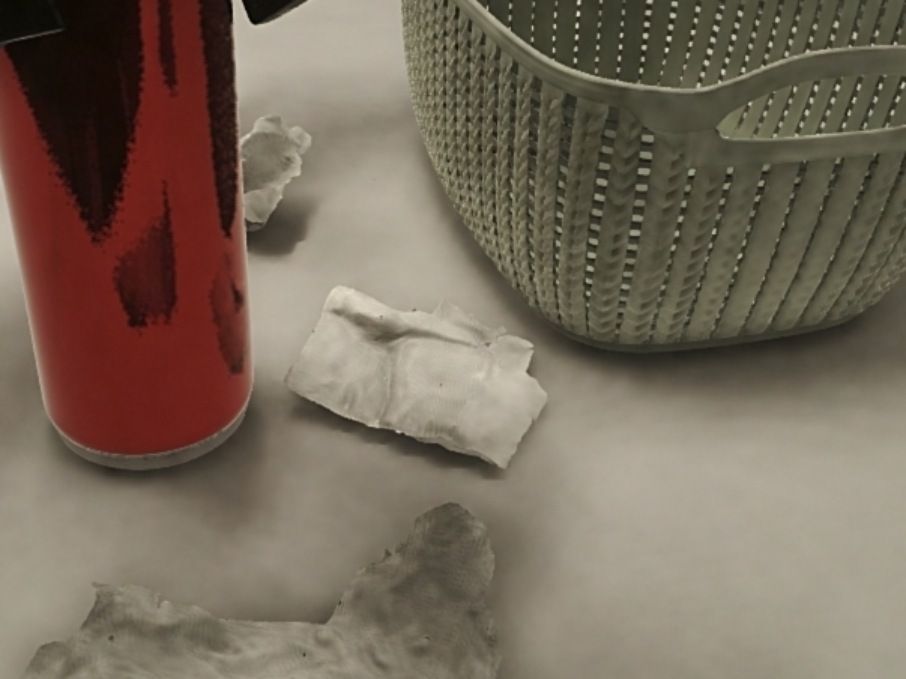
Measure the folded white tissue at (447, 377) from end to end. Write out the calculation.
True span ≈ 6.9 cm
Opposite edges: (315, 328), (539, 412)
Apparent span = sqrt((539 - 315)^2 + (412 - 328)^2) = 239 px
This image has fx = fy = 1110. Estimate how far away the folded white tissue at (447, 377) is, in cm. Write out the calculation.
Distance from the camera = focal length * true span / apparent span = 1110 * 6.9 / 239 = 32.0 cm
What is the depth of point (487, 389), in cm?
31.4
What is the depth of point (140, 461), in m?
0.29
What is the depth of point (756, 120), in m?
0.45
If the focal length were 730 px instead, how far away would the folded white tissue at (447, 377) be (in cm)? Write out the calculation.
Distance from the camera = focal length * true span / apparent span = 730 * 6.9 / 239 = 21.1 cm
